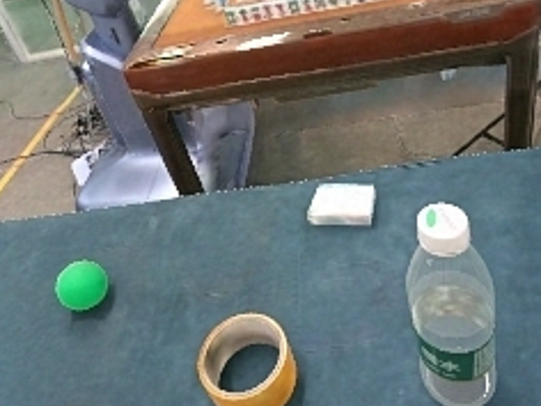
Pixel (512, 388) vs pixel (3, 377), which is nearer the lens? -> Pixel (512, 388).
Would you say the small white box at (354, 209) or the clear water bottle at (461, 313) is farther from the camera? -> The small white box.
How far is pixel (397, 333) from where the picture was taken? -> 518mm.
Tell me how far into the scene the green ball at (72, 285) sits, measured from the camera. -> 607mm.
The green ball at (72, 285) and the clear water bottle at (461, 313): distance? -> 453mm.
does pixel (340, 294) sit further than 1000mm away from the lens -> No.
